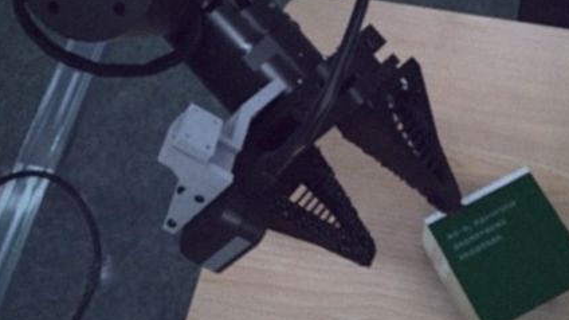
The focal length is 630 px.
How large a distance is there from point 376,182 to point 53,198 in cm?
88.2

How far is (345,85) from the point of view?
11.63 inches

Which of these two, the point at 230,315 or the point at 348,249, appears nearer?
the point at 348,249

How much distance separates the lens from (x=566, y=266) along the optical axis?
0.36 m

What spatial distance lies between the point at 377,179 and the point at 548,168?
129 mm

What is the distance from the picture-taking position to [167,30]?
279mm

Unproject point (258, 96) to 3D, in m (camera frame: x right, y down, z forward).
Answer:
(-0.012, -0.029, 0.285)

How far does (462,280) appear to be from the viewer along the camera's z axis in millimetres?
370

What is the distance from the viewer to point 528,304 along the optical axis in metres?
0.36

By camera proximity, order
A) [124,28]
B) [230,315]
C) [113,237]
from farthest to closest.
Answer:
[113,237] → [230,315] → [124,28]

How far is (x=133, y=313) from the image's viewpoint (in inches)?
43.93

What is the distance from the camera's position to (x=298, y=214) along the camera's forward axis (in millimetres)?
343

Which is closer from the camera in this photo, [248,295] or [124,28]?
[124,28]

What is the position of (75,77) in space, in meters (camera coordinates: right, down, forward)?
(-0.403, -0.161, 1.258)

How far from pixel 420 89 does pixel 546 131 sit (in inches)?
7.97

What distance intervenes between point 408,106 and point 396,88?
0.98 inches

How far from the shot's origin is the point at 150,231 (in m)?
1.15
